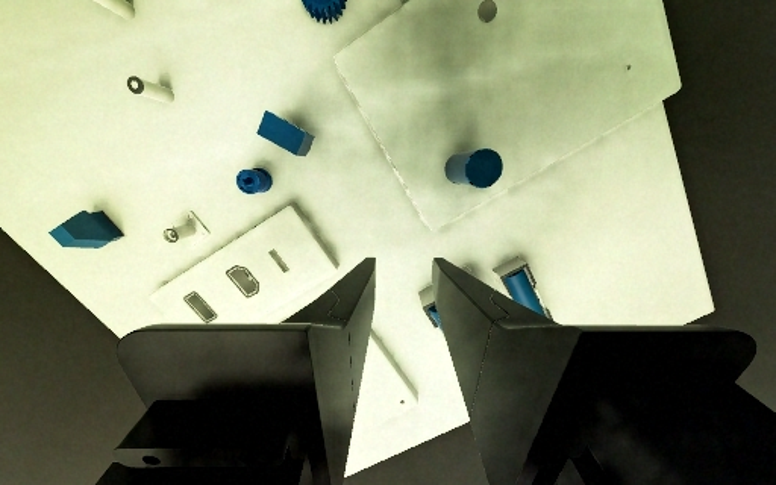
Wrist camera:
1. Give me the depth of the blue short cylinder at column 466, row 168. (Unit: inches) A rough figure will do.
4 in
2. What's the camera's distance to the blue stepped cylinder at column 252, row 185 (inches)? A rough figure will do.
6 in
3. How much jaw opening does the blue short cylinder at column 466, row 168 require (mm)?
15 mm
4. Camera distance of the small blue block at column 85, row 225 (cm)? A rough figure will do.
15 cm
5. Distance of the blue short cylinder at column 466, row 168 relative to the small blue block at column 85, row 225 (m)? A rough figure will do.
0.21 m
